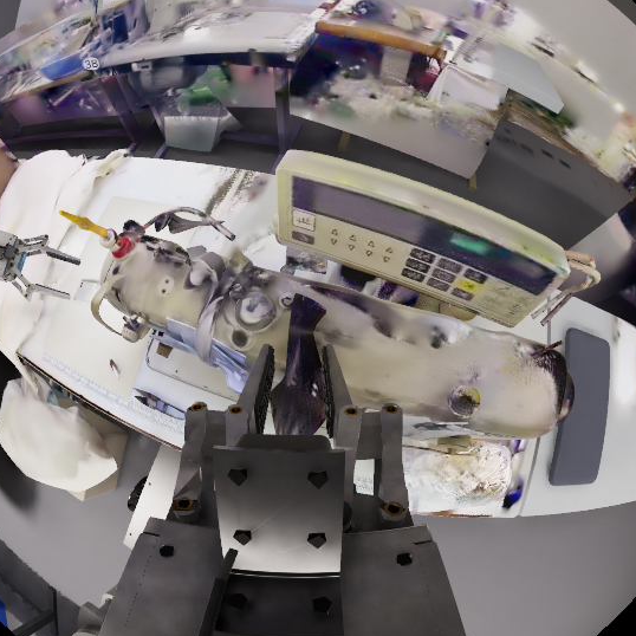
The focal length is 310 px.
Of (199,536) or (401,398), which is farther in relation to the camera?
(401,398)

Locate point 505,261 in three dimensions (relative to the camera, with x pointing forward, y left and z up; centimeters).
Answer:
(19.3, -13.8, 3.9)

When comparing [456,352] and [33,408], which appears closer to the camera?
[456,352]

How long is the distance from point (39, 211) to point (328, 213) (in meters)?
0.75

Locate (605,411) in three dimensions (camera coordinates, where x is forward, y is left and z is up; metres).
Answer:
(0.441, -0.635, -0.218)

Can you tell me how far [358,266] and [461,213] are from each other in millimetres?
97

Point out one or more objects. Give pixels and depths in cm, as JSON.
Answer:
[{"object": "dark blue-grey slab", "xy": [571, 450], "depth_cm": 42.0}, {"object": "white fabric", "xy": [60, 461], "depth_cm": 72.1}, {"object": "cloth strip", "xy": [240, 263], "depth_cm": 24.9}]

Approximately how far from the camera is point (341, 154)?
1539 mm

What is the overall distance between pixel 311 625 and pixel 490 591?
5.976 ft

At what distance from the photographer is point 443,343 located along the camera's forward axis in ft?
0.82

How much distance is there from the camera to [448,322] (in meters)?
0.26

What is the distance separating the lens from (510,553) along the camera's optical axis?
3.251ft

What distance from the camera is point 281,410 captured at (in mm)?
209

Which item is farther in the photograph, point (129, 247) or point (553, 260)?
point (129, 247)

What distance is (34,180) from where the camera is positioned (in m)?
0.51

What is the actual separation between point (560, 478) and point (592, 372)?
231 millimetres

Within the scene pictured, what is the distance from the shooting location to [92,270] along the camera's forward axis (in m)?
0.50

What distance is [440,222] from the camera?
186 millimetres
